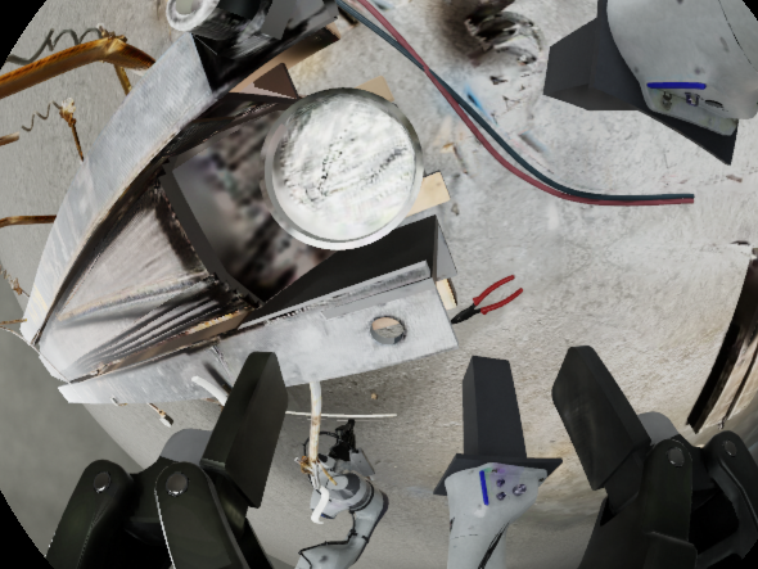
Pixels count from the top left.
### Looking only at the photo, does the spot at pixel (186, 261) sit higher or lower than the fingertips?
In the photo, the spot at pixel (186, 261) appears higher than the fingertips.

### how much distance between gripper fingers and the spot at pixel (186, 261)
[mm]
The gap is 105 millimetres.

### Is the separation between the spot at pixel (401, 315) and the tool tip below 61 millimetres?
Yes.

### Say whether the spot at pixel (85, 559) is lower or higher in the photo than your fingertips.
In the photo, the spot at pixel (85, 559) appears lower than the fingertips.

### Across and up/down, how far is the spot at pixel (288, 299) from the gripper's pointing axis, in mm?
Go 65 millimetres left and 17 millimetres down.

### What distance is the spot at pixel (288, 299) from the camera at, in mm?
156 millimetres from the camera.

